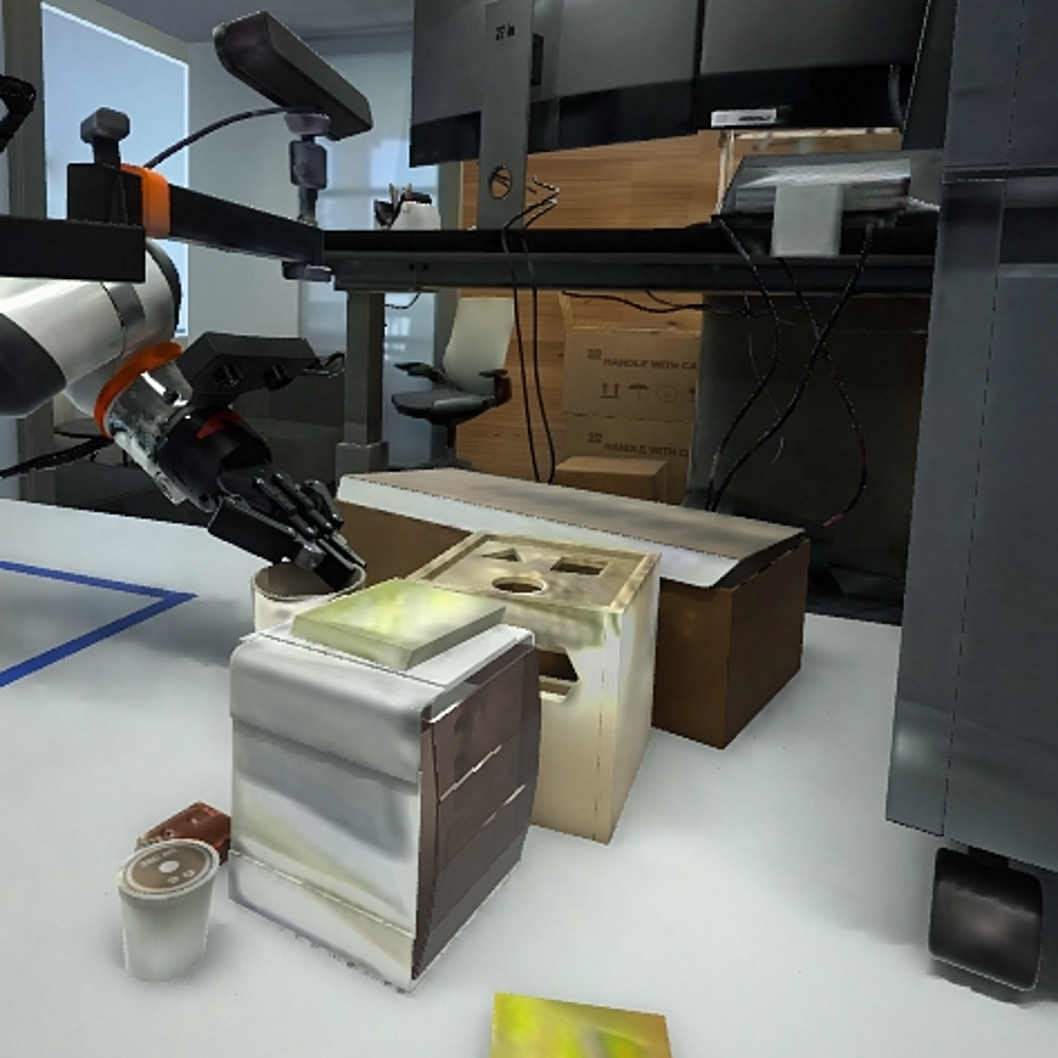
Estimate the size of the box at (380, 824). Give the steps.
Physical span: about 14.3 cm
Edges: (374, 974), (387, 666)
Span in the image = sqrt((387 - 374)^2 + (974 - 666)^2) = 308 px
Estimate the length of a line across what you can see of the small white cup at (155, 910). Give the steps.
Physical span: about 4.0 cm
Edges: (121, 910), (210, 910)
Span in the image = 210 - 121 = 89 px
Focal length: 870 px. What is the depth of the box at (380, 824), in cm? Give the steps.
Distance = focal length * physical span / span in the image = 870 * 14.3 / 308 = 40.4 cm
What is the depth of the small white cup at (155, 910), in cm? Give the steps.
Distance = focal length * physical span / span in the image = 870 * 4.0 / 89 = 39.1 cm
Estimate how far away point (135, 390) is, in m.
0.682
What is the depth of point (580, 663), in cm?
51.0
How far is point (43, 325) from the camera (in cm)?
60.1
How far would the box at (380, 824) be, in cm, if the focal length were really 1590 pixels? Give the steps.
Distance = focal length * physical span / span in the image = 1590 * 14.3 / 308 = 73.8 cm
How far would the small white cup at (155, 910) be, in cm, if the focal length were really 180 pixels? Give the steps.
Distance = focal length * physical span / span in the image = 180 * 4.0 / 89 = 8.1 cm
